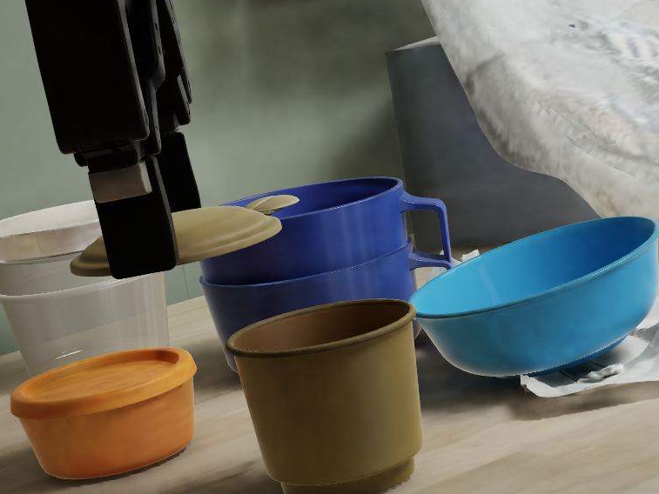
Need to know if the olive brown cup at (325,377) is further from the camera than the small orange container at (111,450). -> no
Need to know if the light blue bowl at (583,308) is further from the camera than the spot at (509,25). -> no
Need to know if the spot at (406,333) is further from the camera than the spot at (406,142). -> no
